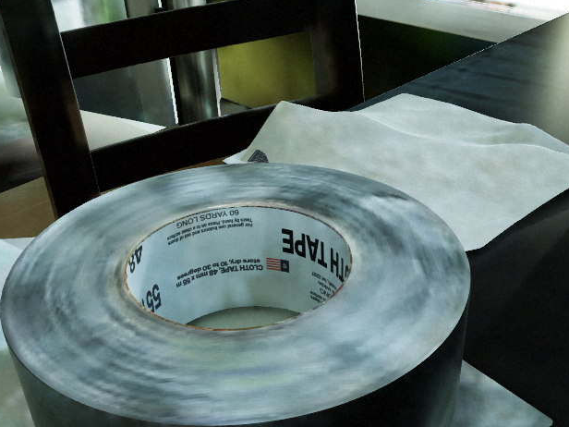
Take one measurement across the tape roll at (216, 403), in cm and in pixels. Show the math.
Physical size ≈ 13.2 cm
Opposite edges: (9, 352), (463, 352)
Size in the image = 463 − 9 = 454 px
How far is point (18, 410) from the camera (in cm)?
25.9
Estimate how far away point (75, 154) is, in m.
0.792
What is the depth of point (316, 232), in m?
0.273
